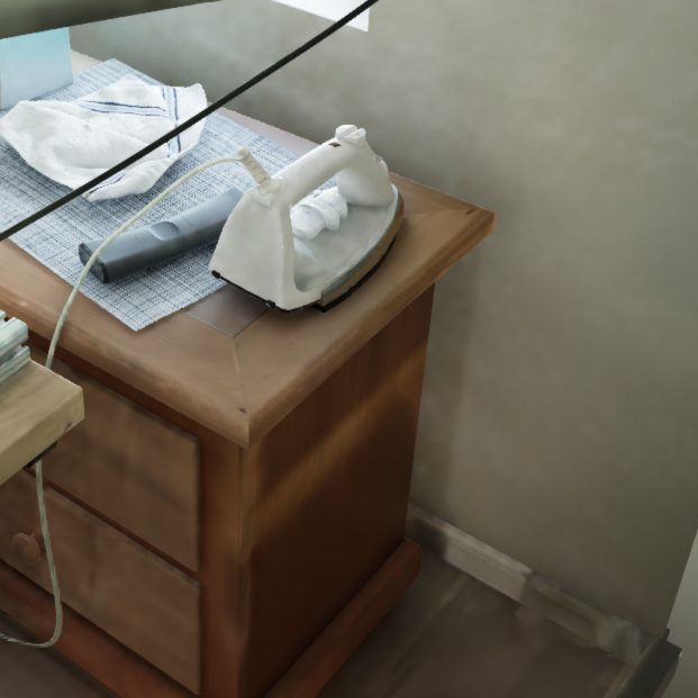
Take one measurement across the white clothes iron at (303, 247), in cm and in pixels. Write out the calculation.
Real span ~ 17.0 cm
Edges: (288, 312), (331, 139)
Span in pixels = sqrt((331 - 288)**2 + (312 - 139)**2) = 178 px
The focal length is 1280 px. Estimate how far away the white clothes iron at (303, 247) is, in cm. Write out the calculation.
Depth = focal length * real span / span in pixels = 1280 * 17.0 / 178 = 122.2 cm
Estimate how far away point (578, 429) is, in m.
1.506
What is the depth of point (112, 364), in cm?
116.5
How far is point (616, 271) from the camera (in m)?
1.367
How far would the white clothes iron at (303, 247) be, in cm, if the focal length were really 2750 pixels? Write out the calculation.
Depth = focal length * real span / span in pixels = 2750 * 17.0 / 178 = 262.6 cm
